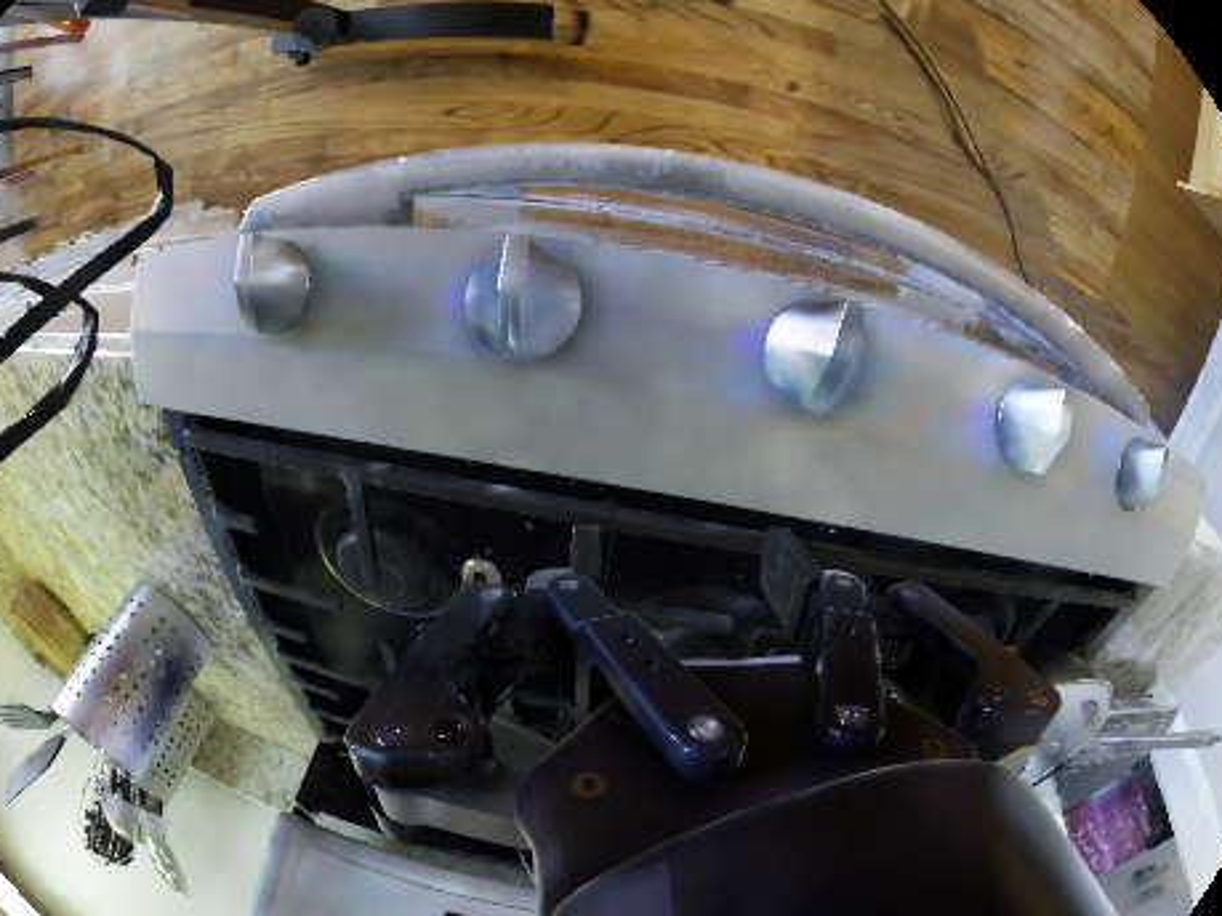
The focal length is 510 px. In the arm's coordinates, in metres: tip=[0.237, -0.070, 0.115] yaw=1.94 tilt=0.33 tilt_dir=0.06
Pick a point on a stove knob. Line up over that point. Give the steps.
Stove knob: pixel (823, 376)
Going straight down, the gripper lands at: (677, 460)
Gap right in the picture ≈ 0.051 m
Gap up in the picture ≈ 0.048 m
Picture right, in the arm's axes = (cos(yaw), sin(yaw)) = (cos(1.94), sin(1.94)) = (-0.361, 0.933)
Picture up, in the arm's axes = (-sin(yaw), cos(yaw)) = (-0.933, -0.361)
Move = gap right × picture right + gap up × picture up = 0.051 × (-0.361, 0.933) + 0.048 × (-0.933, -0.361) = (-0.063, 0.030) m
Goal = tip + move = (0.237, -0.070) + (-0.063, 0.030) = (0.174, -0.040) m
Length of the move = √((-0.063)² + 0.030²) = 0.070 m
Already lined up (within 0.02 m)? 0.070 ≥ 0.02, so no
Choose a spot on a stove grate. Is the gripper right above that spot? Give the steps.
Stove grate: pixel (709, 533)
Going straight down, the gripper lands at: (677, 460)
Gap right in the picture ≈ 0.018 m
Gap up in the picture ≈ -0.033 m
Picture right, in the arm's axes = (cos(yaw), sin(yaw)) = (cos(1.94), sin(1.94)) = (-0.361, 0.933)
Picture up, in the arm's axes = (-sin(yaw), cos(yaw)) = (-0.933, -0.361)
Move = gap right × picture right + gap up × picture up = 0.018 × (-0.361, 0.933) + (-0.033) × (-0.933, -0.361) = (0.024, 0.029) m
Goal = tip + move = (0.237, -0.070) + (0.024, 0.029) = (0.261, -0.041) m
Length of the move = √(0.024² + 0.029²) = 0.038 m
Lined up (within 0.02 m)? 0.038 ≥ 0.02, so no
